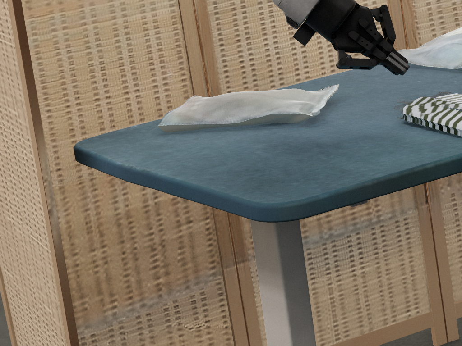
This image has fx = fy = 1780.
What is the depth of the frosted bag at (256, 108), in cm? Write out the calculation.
Physical size: about 27.9 cm
Edge pixels: (164, 115), (325, 103)
Apparent size = sqrt((325 - 164)^2 + (115 - 103)^2) = 161 px
Depth = focal length * physical size / apparent size = 1780 * 27.9 / 161 = 308.5 cm
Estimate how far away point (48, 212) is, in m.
2.971
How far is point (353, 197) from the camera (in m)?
2.559
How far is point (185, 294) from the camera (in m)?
3.655
